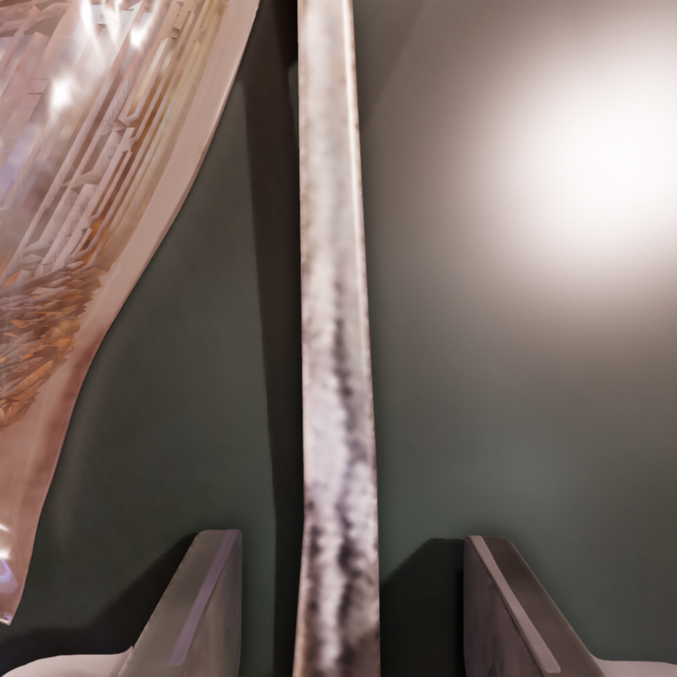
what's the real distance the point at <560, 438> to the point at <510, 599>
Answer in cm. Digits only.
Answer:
3.5
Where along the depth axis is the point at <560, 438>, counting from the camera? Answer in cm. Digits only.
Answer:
9.6
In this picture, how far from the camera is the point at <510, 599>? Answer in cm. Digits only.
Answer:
6.8
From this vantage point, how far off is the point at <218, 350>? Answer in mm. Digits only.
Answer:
96
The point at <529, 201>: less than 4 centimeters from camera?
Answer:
no
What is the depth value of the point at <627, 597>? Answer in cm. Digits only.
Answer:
9.5
